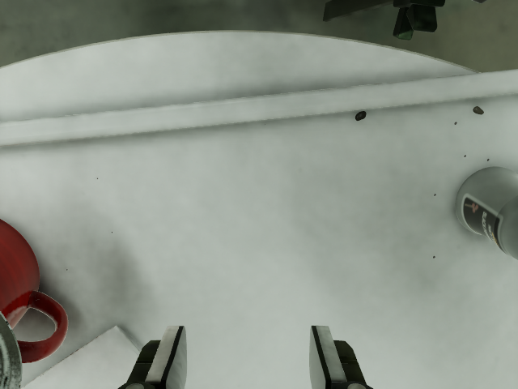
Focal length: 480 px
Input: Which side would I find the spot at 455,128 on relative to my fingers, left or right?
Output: right
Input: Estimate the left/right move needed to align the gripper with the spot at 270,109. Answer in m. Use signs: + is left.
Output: -0.010
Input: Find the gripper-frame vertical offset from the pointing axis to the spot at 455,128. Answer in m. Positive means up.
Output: 0.073
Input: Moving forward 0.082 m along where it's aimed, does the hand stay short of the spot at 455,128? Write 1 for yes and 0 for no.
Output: 1
